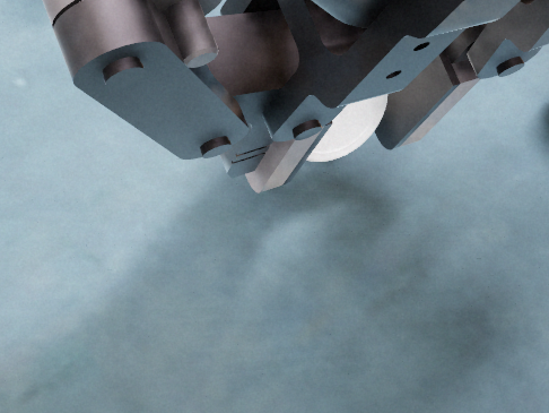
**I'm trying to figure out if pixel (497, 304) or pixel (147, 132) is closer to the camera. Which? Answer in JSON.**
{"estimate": "pixel (147, 132)"}

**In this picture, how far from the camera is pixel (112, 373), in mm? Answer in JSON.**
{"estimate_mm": 224}

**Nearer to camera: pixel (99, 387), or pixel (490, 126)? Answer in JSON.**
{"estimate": "pixel (99, 387)"}

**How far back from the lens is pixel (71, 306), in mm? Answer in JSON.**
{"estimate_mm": 238}

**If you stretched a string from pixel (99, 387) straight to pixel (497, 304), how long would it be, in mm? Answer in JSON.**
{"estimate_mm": 78}

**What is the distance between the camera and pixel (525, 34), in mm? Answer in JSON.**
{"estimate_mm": 191}

